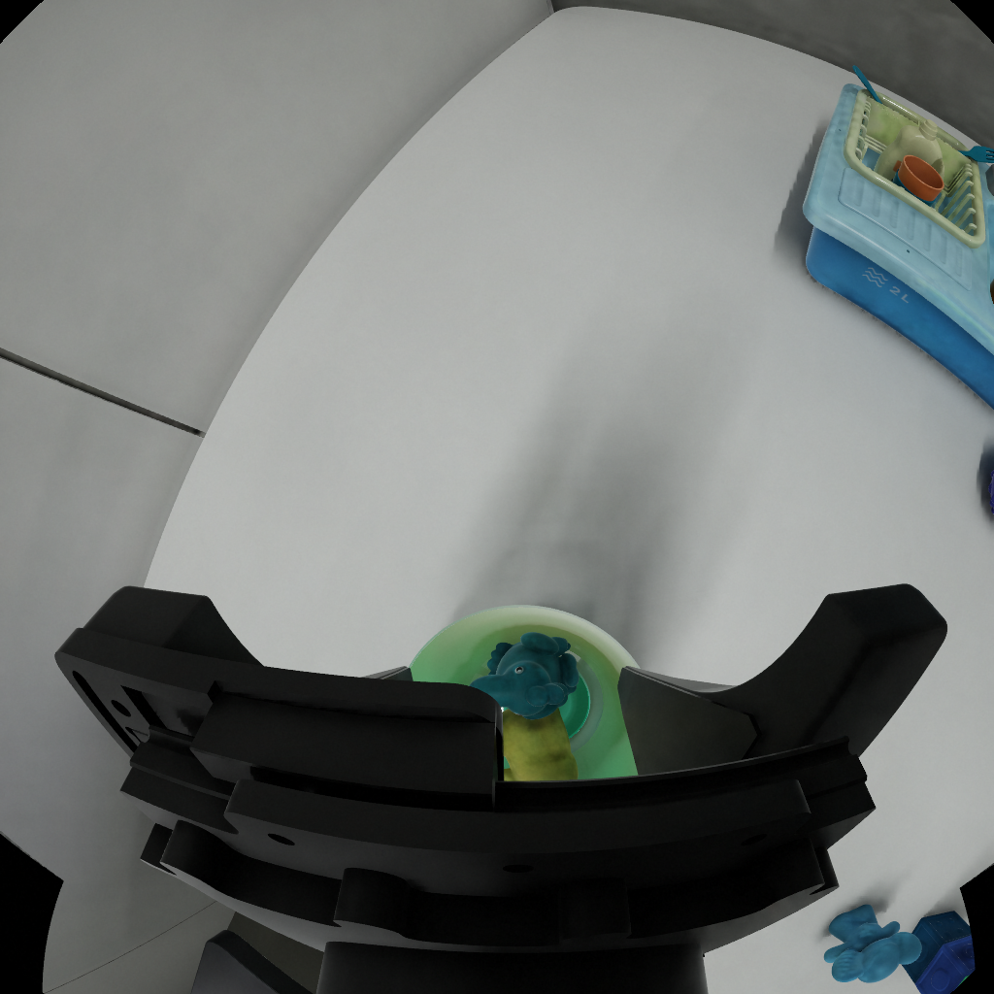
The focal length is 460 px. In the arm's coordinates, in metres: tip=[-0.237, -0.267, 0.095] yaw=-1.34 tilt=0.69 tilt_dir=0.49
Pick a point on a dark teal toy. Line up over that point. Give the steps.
Dark teal toy: pixel (534, 665)
Spot straight below the gripper: (560, 633)
Gap right in the image ≈ -0.011 m
Gap up in the image ≈ -0.014 m
Image right, in the arm's axes = (cos(yaw), sin(yaw)) = (cos(-1.34), sin(-1.34)) = (0.229, -0.973)
Image up, in the arm's axes = (-sin(yaw), cos(yaw)) = (0.973, 0.229)
Move = gap right × image right + gap up × image up = -0.011 × (0.229, -0.973) + (-0.014) × (0.973, 0.229) = (-0.016, 0.007) m
New position = tip + move = (-0.237, -0.267) + (-0.016, 0.007) = (-0.253, -0.260) m
Length of the move = √((-0.016)² + 0.007²) = 0.017 m
Lined up already (within 0.02 m)? 0.017 < 0.02, so yes
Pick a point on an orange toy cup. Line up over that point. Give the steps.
Orange toy cup: pixel (920, 185)
Spot straight below the gripper: (560, 633)
Gap right in the image ≈ 0.316 m
Gap up in the image ≈ 0.309 m
Image right, in the arm's axes = (cos(yaw), sin(yaw)) = (cos(-1.34), sin(-1.34)) = (0.229, -0.973)
Image up, in the arm's axes = (-sin(yaw), cos(yaw)) = (0.973, 0.229)
Move = gap right × image right + gap up × image up = 0.316 × (0.229, -0.973) + 0.309 × (0.973, 0.229) = (0.373, -0.237) m
New position = tip + move = (-0.237, -0.267) + (0.373, -0.237) = (0.136, -0.504) m
Length of the move = √(0.373² + (-0.237)²) = 0.442 m
Lined up already (within 0.02 m)? 0.442 ≥ 0.02, so no
